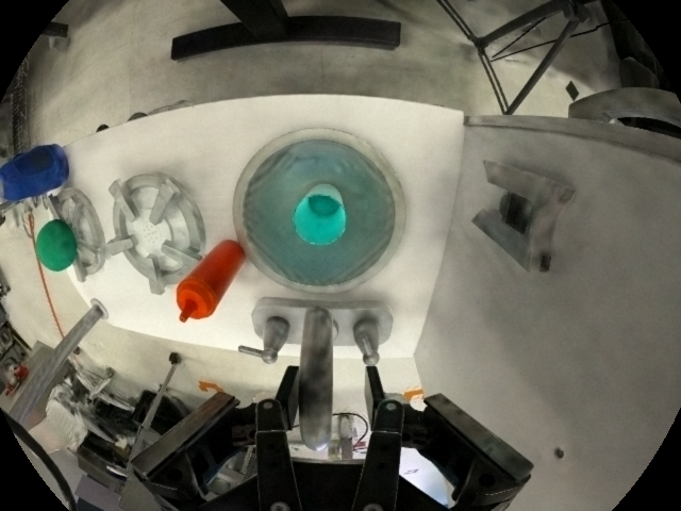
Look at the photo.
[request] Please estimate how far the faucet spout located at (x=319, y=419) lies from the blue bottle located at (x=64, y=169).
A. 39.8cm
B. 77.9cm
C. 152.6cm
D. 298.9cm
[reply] A. 39.8cm
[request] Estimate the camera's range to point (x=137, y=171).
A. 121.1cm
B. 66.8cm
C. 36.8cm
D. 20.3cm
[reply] D. 20.3cm
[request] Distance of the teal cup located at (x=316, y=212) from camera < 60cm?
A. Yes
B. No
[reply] A. Yes
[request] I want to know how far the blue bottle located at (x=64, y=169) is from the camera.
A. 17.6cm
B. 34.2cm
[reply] A. 17.6cm
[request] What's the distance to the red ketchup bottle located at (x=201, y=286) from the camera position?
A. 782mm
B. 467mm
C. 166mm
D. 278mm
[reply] C. 166mm
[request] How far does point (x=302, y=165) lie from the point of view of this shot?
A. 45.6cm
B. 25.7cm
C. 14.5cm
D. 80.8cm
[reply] B. 25.7cm
